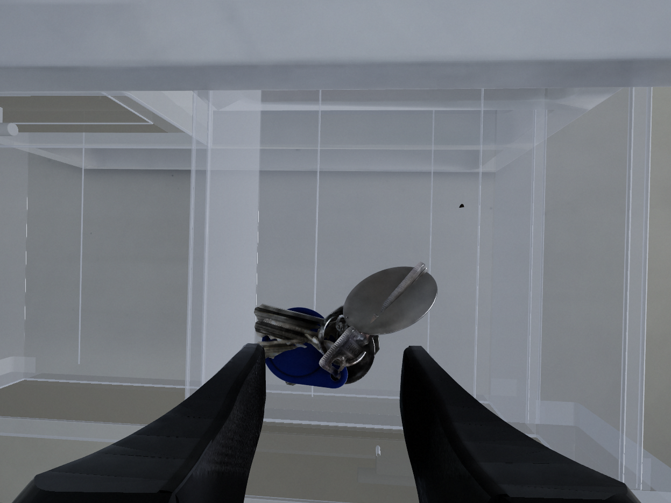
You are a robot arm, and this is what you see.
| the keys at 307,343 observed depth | 17.4 centimeters |
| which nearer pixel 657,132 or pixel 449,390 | pixel 449,390 |
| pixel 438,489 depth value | 8.0 centimeters |
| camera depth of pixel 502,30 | 10.2 centimeters |
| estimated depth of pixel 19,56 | 11.3 centimeters |
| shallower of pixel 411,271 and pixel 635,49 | pixel 635,49 |
